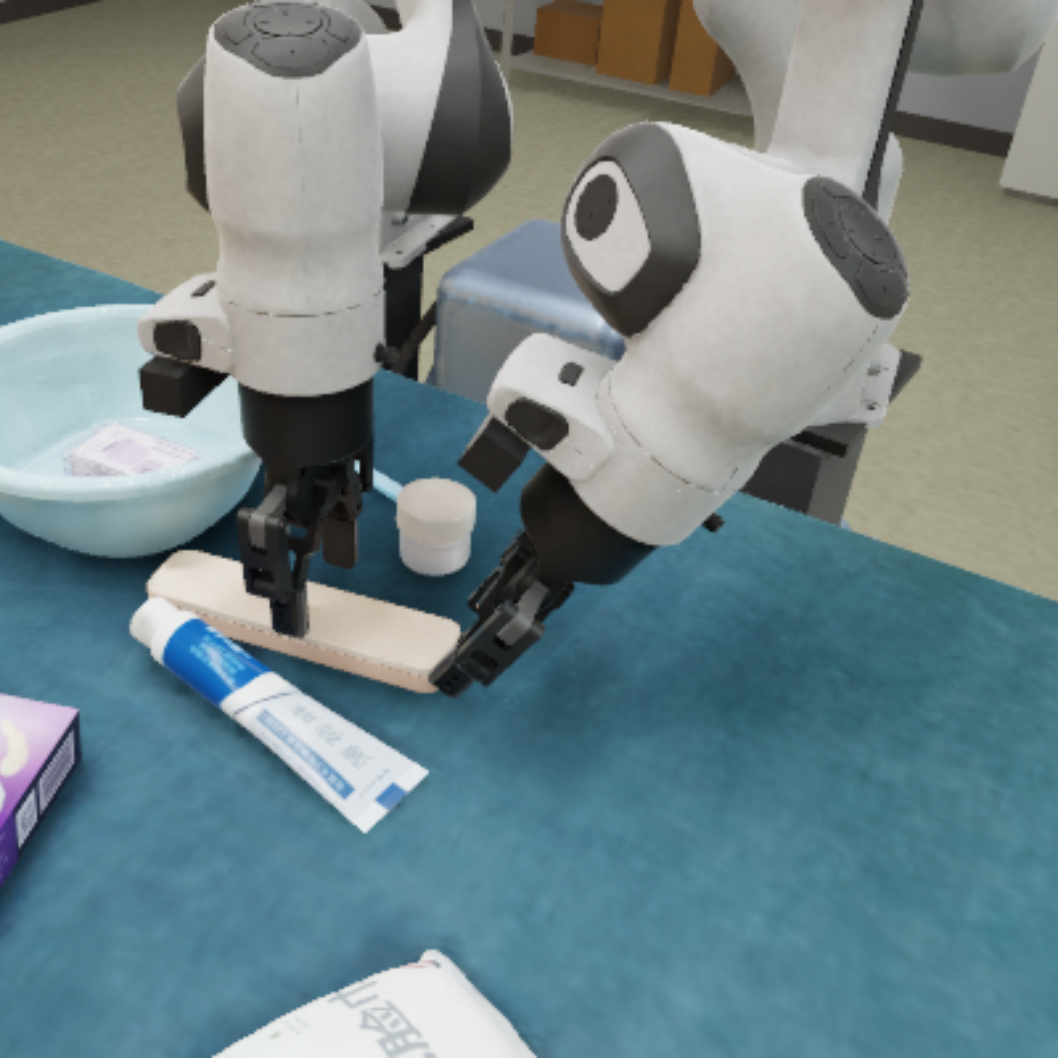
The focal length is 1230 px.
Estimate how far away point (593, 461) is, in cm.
60.3
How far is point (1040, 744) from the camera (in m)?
0.741
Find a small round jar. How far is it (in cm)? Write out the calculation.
Location: (450, 554)
Opposite edges: (399, 553), (467, 556)
Apparent size = √((467 − 399)² + (556 − 553)²) = 68 px
Physical size ≈ 4.7 cm
Distance = focal length × physical size / apparent size = 1230 × 4.7 / 68 = 85.0 cm
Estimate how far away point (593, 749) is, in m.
0.718
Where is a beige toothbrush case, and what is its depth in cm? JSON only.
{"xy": [324, 657], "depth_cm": 75.8}
